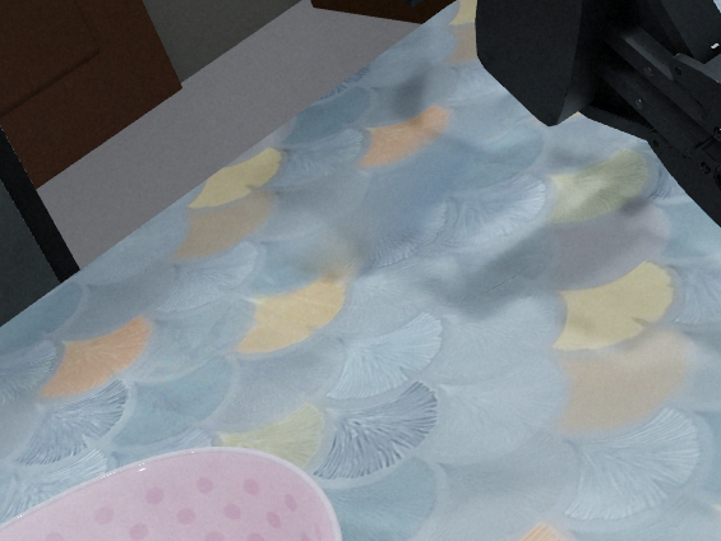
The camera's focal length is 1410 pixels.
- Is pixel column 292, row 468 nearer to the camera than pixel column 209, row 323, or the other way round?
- Pixel column 292, row 468.
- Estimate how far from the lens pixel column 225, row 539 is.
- Close to 18.2 inches.
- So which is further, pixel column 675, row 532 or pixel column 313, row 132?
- That would be pixel column 313, row 132.
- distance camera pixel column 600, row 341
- It's about 21.3 inches away.
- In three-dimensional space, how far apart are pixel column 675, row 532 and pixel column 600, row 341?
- Looks like 4.4 inches.
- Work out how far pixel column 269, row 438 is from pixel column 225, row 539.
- 4.1 inches or so.
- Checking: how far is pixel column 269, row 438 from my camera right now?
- The camera is 22.2 inches from pixel column 269, row 438.
